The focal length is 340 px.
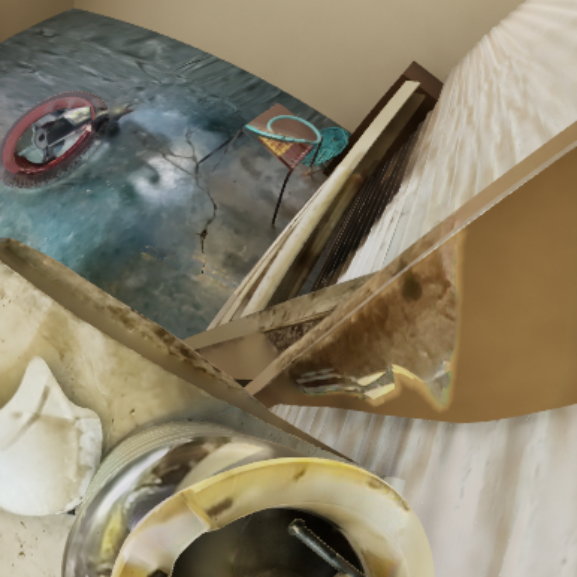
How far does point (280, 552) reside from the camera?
86mm

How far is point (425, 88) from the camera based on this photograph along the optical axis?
1.304 m

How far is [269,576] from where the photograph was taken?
7.8 centimetres

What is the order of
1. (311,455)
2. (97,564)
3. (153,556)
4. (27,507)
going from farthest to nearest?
(311,455)
(27,507)
(97,564)
(153,556)

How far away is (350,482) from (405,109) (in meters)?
1.391

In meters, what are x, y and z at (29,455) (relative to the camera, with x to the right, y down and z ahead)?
(-0.183, 0.099, 0.168)

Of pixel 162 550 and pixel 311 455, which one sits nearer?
pixel 162 550

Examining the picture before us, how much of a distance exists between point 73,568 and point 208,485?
8.0 centimetres

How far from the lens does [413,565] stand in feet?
0.243

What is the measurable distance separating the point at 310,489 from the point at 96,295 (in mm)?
282

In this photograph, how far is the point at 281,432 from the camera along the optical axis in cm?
26.2

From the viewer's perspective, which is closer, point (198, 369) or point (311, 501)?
point (311, 501)

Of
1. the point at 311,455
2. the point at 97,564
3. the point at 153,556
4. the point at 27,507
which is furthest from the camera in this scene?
the point at 311,455

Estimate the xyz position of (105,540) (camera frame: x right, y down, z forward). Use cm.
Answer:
(-6.9, 8.2, 8.5)

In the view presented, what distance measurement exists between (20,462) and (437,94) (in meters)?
1.782

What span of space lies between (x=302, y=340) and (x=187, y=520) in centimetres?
32.6

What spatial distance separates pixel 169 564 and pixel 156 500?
44mm

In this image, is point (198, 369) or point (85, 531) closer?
point (85, 531)

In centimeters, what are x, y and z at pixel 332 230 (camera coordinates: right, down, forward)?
(14.3, -19.3, 112.8)

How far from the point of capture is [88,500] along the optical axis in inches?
3.78

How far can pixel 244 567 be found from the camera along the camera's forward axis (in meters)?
0.080

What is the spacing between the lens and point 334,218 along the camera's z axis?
1.133 m

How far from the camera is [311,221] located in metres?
1.071
